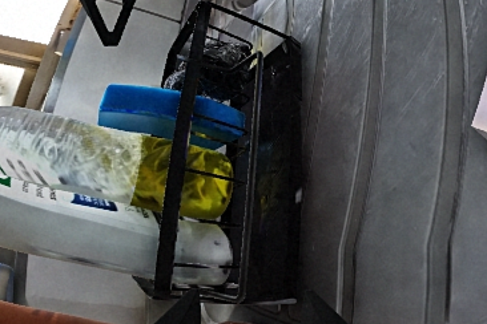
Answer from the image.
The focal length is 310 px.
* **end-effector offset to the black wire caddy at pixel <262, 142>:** right by 1 cm; up by 0 cm; forward by 20 cm
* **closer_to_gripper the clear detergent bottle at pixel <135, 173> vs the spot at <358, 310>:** the spot at <358, 310>
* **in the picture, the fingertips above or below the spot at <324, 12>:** below
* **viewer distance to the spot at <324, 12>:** 25 cm
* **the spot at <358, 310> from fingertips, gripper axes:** right by 6 cm; down by 6 cm; forward by 5 cm
